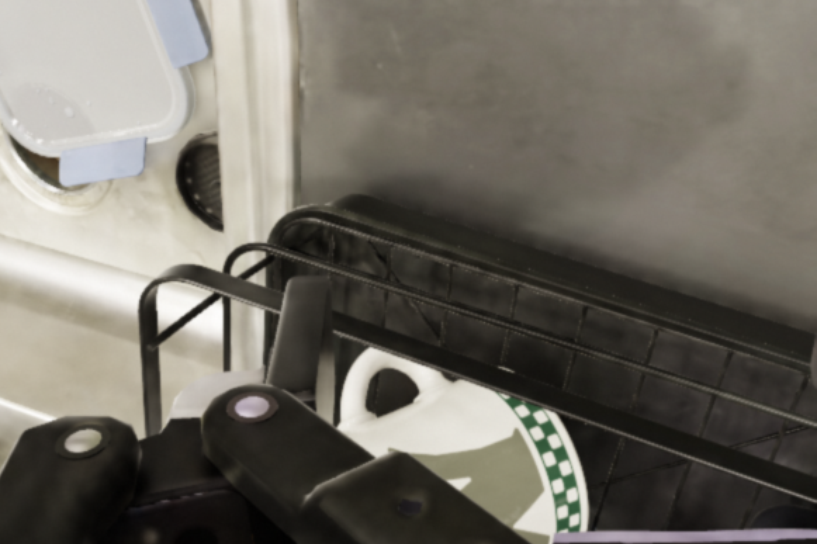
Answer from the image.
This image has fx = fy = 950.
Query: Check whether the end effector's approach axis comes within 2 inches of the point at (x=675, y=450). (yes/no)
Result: no
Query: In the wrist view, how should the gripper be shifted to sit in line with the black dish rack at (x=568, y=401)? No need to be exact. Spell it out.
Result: right: one inch and down: three inches
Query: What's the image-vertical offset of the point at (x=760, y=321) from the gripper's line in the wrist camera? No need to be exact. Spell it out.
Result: down: four inches
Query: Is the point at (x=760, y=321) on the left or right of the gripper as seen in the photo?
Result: right
